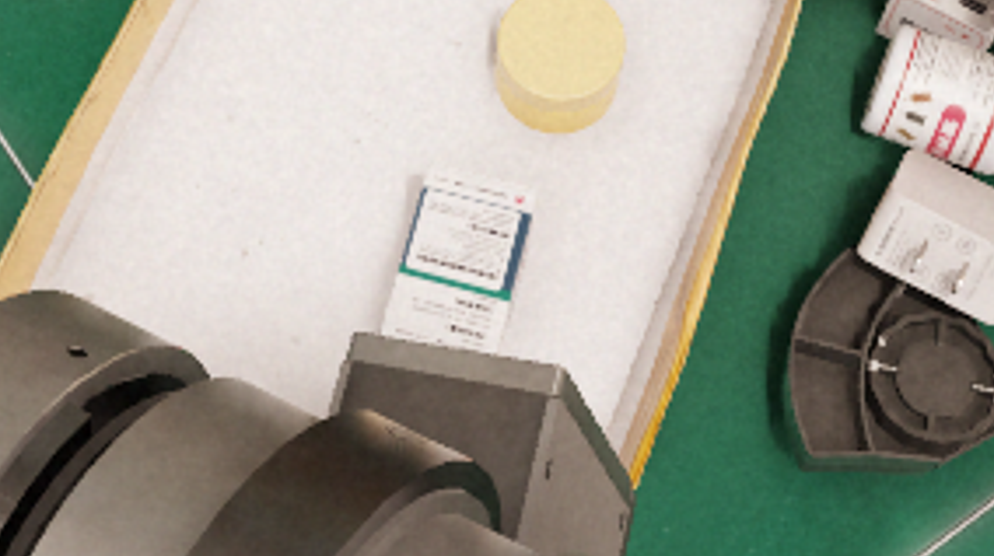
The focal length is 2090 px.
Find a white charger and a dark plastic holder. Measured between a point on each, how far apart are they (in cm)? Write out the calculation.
White charger: pixel (974, 229), depth ≈ 60.9 cm
Dark plastic holder: pixel (883, 340), depth ≈ 61.8 cm
Gap in the image plane ≈ 4.2 cm
Depth gap = 61.8 - 60.9 = 0.9 cm
Straight-line distance = √(gap in the image plane² + depth gap²) = √(4.2² + 0.9²) = 4.3 cm
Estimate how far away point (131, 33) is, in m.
0.661
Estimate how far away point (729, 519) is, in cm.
62.4
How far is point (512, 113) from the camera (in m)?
0.677
